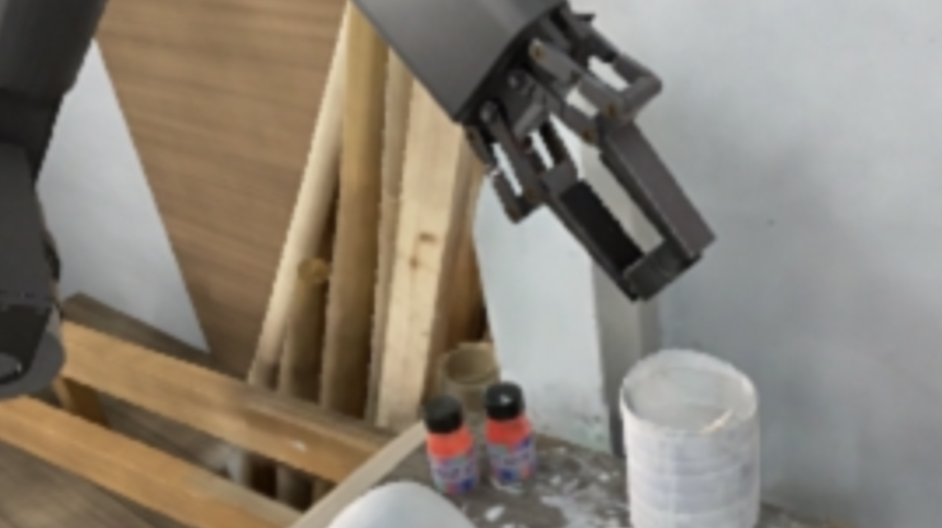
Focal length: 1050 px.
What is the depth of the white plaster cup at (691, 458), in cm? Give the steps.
Actual size ~ 9.3 cm
Edge pixels: (626, 458), (759, 458)
Size in the image = 759 - 626 = 133 px
Distance from the camera = focal length * actual size / size in the image = 1050 * 9.3 / 133 = 73.4 cm
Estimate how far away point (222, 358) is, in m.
2.04
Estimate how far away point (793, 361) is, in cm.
113.0
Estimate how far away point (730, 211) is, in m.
1.06
